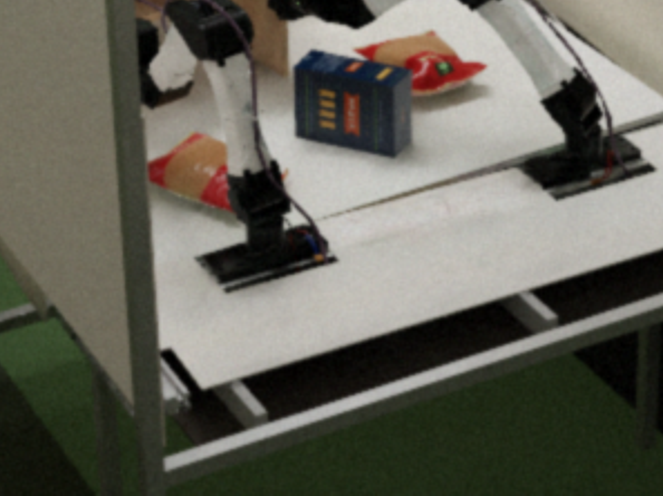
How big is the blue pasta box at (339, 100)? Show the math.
Real size ≈ 20.8 cm
Edge pixels: (295, 92), (410, 115)
Size in pixels = √((410 - 295)² + (115 - 92)²) = 117 px
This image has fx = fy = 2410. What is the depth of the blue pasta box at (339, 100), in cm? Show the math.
Depth = focal length × real size / size in pixels = 2410 × 20.8 / 117 = 428.4 cm
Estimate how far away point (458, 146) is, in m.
4.26
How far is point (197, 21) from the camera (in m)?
3.85
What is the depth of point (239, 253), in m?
3.94
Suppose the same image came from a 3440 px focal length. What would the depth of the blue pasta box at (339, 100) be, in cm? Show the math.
Depth = focal length × real size / size in pixels = 3440 × 20.8 / 117 = 611.6 cm
